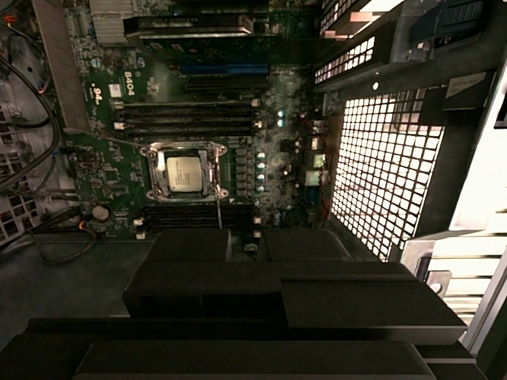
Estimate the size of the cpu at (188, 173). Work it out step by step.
True span ≈ 4.8 cm
Opposite edges: (163, 173), (203, 173)
Span in pixels = 203 − 163 = 40 px
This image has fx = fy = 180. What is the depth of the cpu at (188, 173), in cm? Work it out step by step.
Distance from the camera = focal length × true span / span in pixels = 180 × 4.8 / 40 = 21.6 cm
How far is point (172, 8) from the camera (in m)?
0.176
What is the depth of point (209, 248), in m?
0.043
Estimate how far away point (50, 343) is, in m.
0.032
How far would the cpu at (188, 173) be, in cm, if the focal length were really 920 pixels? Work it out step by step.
Distance from the camera = focal length × true span / span in pixels = 920 × 4.8 / 40 = 110.4 cm
